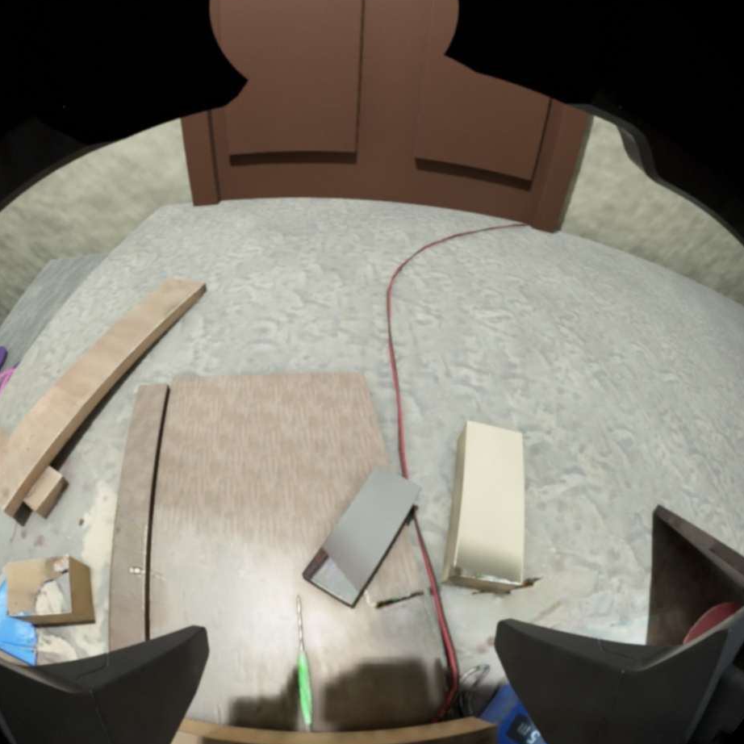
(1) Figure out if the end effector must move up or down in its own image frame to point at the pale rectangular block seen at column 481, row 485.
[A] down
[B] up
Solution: [B]
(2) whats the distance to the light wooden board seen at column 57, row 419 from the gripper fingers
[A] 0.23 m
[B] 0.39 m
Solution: [B]
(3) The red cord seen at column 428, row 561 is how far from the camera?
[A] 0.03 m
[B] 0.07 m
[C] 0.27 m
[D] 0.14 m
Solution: [C]
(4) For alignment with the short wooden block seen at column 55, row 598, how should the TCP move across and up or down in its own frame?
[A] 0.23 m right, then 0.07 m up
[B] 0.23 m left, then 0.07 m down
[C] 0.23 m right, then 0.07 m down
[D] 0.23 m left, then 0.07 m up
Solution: [B]
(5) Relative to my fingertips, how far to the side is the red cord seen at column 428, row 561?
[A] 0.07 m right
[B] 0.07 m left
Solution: [A]
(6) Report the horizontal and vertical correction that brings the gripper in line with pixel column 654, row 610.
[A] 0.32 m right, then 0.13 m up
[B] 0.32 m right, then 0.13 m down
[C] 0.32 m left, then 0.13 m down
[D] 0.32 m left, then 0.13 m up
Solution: [B]
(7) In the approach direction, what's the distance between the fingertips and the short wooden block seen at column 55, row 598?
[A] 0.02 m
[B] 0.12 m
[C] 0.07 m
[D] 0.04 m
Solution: [B]
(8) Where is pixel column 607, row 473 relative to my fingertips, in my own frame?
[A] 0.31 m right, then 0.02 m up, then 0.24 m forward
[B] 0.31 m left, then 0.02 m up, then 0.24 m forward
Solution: [A]
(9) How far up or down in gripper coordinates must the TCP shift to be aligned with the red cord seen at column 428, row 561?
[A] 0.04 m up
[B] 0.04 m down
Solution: [B]
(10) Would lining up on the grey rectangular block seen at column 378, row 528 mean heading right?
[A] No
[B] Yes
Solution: [B]
